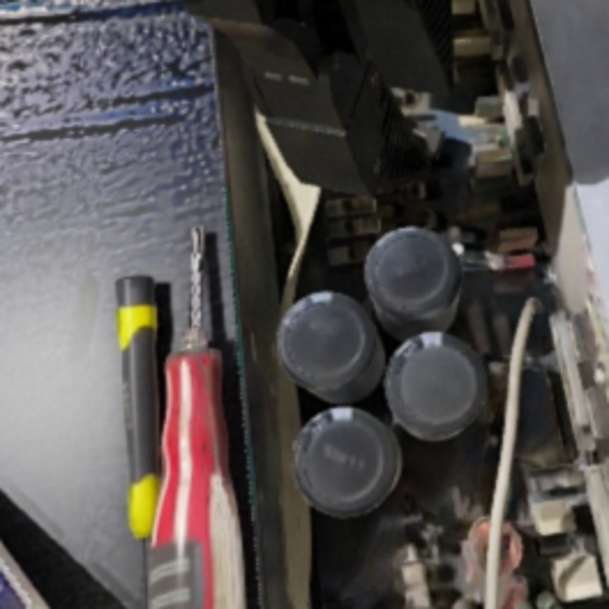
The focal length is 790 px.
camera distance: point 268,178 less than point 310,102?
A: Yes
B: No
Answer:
B
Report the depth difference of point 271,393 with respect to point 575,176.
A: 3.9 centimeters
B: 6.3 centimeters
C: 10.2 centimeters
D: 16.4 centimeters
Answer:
A
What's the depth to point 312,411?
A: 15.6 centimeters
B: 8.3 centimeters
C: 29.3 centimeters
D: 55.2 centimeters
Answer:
C
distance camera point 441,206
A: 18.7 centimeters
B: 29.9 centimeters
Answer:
B
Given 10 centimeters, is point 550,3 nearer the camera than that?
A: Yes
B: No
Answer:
B
